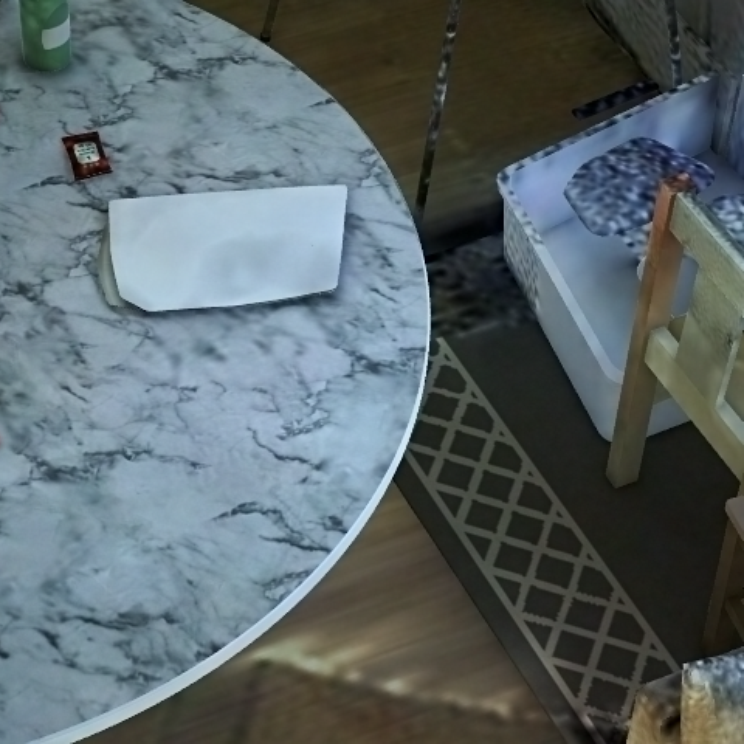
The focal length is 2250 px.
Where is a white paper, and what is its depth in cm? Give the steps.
Position in the image: (247, 237)
Opposite edges: (97, 258), (342, 242)
Size in pixels = √((342 − 97)² + (258 − 242)²) = 246 px
True size ≈ 22.7 cm
Depth = focal length × true size / size in pixels = 2250 × 22.7 / 246 = 207.6 cm
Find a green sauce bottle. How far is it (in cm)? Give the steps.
Position in the image: (36, 47)
Opposite edges: (21, 37), (69, 34)
Size in pixels = √((69 − 21)² + (37 − 34)²) = 48 px
True size ≈ 4.7 cm
Depth = focal length × true size / size in pixels = 2250 × 4.7 / 48 = 220.3 cm
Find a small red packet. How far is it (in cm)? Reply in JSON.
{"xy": [86, 144], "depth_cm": 218.7}
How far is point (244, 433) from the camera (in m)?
1.940
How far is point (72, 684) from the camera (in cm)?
176.0
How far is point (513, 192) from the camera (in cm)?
304.9
